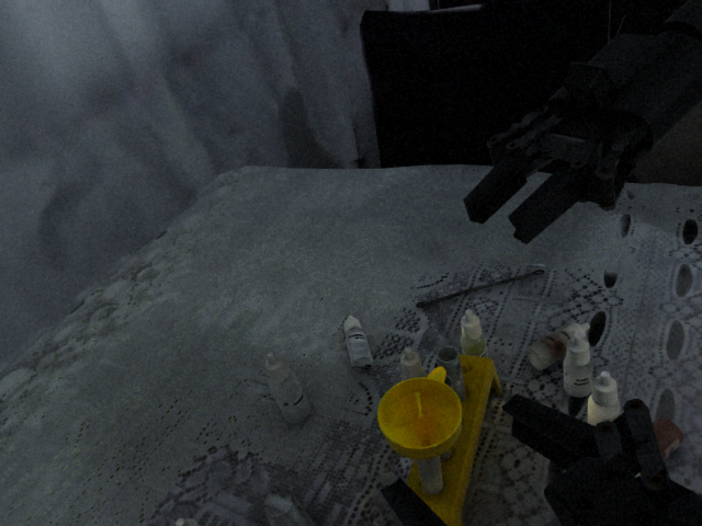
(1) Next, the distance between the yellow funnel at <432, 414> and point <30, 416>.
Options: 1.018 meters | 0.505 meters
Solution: 0.505 meters
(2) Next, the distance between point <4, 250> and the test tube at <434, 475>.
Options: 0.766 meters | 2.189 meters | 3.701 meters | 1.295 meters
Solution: 0.766 meters
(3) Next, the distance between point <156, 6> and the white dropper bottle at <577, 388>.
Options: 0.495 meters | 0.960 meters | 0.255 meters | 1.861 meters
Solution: 0.960 meters
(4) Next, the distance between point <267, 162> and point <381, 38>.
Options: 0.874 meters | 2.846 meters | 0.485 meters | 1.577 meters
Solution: 0.485 meters
